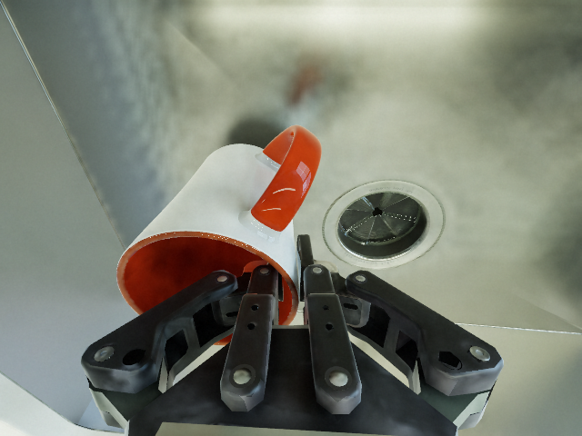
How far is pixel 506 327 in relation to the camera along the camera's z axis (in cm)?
35.0

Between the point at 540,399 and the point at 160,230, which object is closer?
the point at 160,230

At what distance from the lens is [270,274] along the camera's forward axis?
12.4cm

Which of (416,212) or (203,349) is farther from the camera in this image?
(416,212)

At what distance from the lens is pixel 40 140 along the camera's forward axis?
0.715ft

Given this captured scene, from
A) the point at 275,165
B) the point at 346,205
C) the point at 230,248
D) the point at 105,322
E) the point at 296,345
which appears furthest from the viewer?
the point at 105,322

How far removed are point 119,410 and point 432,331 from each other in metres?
0.097

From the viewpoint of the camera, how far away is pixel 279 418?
2.78 inches

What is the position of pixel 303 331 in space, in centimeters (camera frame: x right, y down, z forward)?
(0.4, 4.0, 9.9)

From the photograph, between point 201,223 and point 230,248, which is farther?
point 230,248

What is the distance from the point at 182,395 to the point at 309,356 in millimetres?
37

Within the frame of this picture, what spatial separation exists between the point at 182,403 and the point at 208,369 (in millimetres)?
11

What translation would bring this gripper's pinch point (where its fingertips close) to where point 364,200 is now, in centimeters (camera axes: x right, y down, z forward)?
(7.7, -3.8, 12.4)

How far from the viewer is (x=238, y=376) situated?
0.073 metres

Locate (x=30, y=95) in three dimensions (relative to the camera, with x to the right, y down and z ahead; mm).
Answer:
(-192, -90, 208)

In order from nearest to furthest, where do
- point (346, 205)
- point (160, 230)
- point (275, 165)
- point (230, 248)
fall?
1. point (160, 230)
2. point (275, 165)
3. point (230, 248)
4. point (346, 205)

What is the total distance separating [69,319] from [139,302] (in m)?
0.167

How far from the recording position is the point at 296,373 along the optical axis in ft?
0.271

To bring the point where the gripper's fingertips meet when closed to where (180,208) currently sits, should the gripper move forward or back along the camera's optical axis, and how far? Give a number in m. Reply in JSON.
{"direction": "back", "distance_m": 0.044}

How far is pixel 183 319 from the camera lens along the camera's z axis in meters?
0.105

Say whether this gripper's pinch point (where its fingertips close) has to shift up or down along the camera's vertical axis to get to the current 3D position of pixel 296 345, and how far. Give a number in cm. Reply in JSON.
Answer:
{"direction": "down", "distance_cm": 2.3}

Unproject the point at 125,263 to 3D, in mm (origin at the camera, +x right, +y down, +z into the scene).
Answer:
(-74, 20, 126)

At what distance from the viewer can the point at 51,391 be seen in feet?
0.787

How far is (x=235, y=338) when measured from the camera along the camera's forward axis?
0.086 m

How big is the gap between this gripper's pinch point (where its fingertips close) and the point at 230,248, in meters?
0.063

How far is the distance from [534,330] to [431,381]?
379 millimetres

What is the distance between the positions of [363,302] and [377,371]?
37 mm
